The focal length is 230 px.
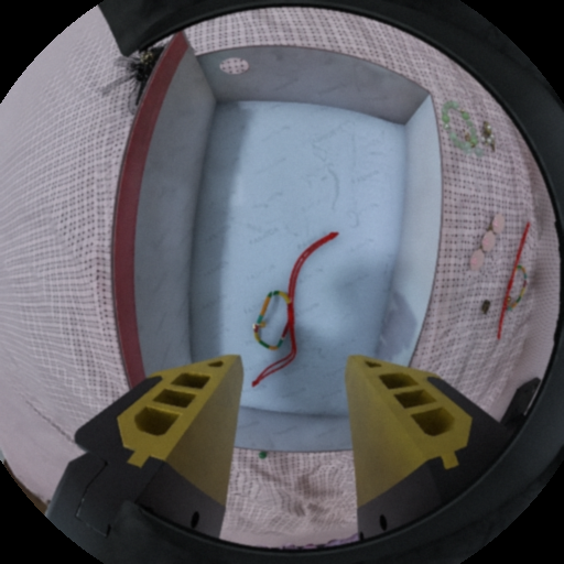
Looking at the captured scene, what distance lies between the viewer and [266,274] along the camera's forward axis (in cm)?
17.2

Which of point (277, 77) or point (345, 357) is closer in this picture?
point (277, 77)

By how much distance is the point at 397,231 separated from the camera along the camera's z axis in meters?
0.161

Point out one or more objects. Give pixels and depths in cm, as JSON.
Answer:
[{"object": "green beaded bracelet", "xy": [465, 116], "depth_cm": 12.8}, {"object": "pink flower hair clip", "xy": [496, 225], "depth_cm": 14.6}, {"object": "red rainbow string bracelet", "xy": [511, 280], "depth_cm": 15.9}]

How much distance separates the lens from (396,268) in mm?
165

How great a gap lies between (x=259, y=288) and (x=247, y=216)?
5.5 cm

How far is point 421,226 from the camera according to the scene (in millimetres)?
133

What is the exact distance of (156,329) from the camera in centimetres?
12.9

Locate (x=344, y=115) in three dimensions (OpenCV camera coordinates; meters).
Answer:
(0.049, -0.131, 0.143)

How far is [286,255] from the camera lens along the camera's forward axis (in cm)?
16.8

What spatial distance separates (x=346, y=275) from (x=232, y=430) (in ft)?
0.432

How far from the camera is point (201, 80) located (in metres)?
0.106

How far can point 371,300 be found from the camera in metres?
0.173

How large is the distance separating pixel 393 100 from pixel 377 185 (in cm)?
7.0

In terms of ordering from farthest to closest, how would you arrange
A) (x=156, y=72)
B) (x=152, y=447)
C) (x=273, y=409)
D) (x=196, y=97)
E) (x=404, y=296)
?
(x=273, y=409) > (x=404, y=296) > (x=196, y=97) > (x=156, y=72) > (x=152, y=447)

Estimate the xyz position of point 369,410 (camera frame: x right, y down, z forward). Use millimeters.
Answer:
(28, 41, 62)

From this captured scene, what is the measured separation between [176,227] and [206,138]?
3.06 inches

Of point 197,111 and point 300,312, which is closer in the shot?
point 197,111
